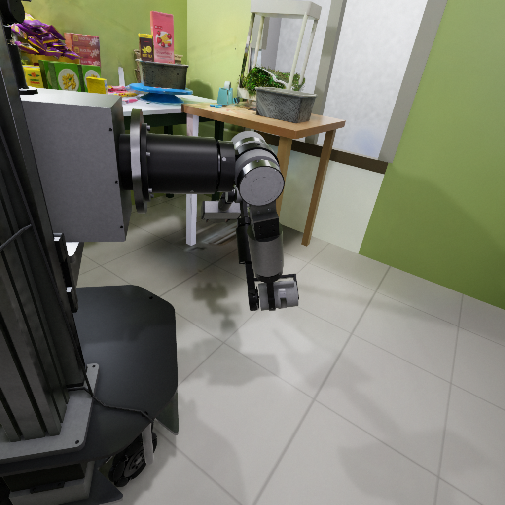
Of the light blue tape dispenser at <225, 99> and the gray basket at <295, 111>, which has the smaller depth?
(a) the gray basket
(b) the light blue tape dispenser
(a) the gray basket

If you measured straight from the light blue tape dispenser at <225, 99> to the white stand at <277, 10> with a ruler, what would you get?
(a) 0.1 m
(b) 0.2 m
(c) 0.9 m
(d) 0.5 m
(d) 0.5 m

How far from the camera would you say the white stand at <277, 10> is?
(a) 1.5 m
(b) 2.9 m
(a) 1.5 m

